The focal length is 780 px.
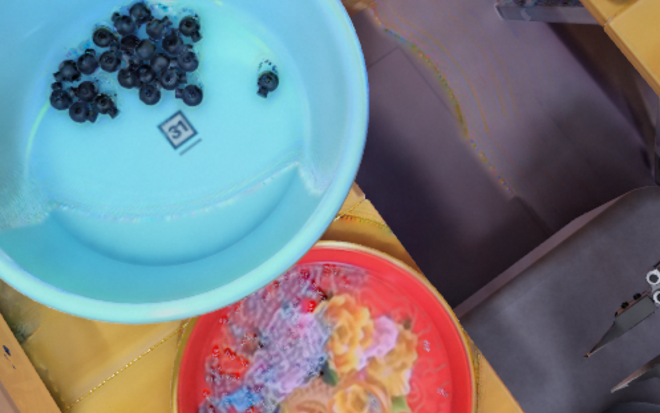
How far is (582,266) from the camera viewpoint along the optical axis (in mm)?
862

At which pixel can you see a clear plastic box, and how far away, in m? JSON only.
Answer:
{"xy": [23, 409], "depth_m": 0.512}

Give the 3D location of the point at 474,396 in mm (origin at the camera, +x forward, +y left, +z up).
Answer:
(575, -106, -139)

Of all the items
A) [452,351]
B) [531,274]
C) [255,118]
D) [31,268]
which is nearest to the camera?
[31,268]

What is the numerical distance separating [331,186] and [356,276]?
107 mm

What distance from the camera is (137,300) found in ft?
1.733

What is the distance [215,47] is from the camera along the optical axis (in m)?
0.646

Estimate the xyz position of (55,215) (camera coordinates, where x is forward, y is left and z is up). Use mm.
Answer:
(611, 216, -7)

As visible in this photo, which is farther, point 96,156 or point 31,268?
point 96,156

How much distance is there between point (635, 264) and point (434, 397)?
376 millimetres

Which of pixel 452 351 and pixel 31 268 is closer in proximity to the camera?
pixel 31 268

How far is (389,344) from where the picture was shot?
0.606m

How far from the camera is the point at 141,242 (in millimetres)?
617

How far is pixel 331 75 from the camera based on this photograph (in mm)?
575

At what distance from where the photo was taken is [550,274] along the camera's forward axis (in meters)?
0.860

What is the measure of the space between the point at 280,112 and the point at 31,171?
0.203 m

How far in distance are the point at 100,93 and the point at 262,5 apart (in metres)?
0.148

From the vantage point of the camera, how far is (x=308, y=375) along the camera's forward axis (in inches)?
23.59
